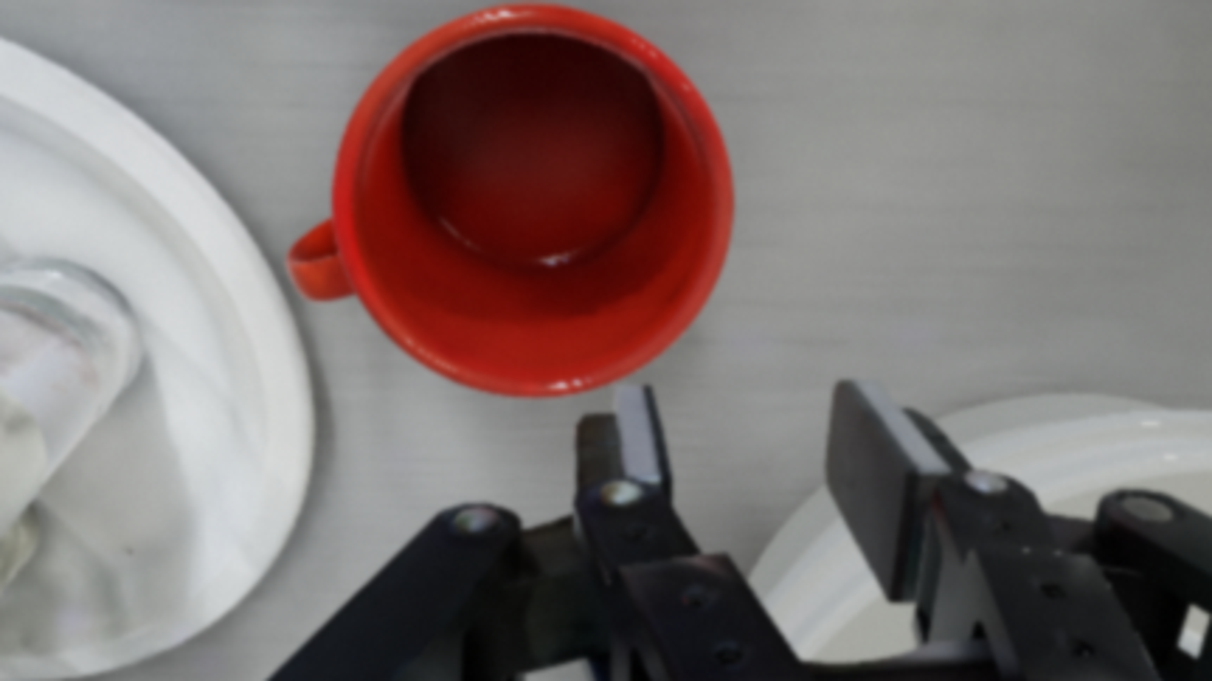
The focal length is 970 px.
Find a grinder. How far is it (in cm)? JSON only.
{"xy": [29, 322], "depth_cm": 26.0}
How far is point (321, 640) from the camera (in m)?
0.097
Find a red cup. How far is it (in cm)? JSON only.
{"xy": [516, 164], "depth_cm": 29.1}
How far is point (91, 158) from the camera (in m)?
0.272
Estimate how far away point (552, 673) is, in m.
0.385
